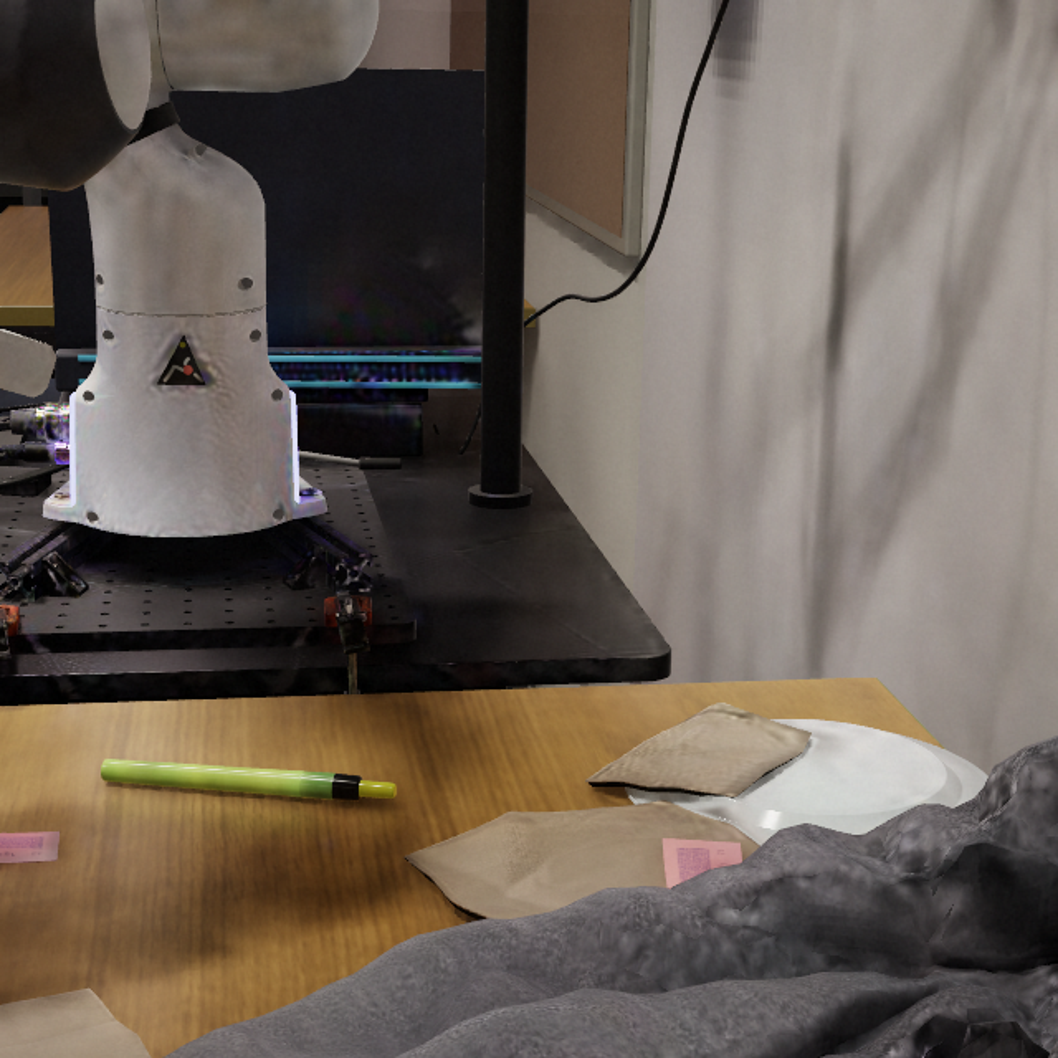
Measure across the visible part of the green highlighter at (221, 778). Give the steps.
Physical size ≈ 15.2 cm
Endpoints: (100, 771), (396, 790)
Size in the image = √((396 - 100)² + (790 - 771)²) = 297 px
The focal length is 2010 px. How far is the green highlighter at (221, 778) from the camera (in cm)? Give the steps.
Depth = focal length · physical size / size in the image = 2010 · 15.2 / 297 = 102.9 cm
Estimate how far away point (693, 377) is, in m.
2.022
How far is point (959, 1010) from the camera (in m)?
0.729
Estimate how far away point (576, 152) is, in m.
2.560
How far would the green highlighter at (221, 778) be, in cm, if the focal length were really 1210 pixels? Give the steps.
Depth = focal length · physical size / size in the image = 1210 · 15.2 / 297 = 61.9 cm
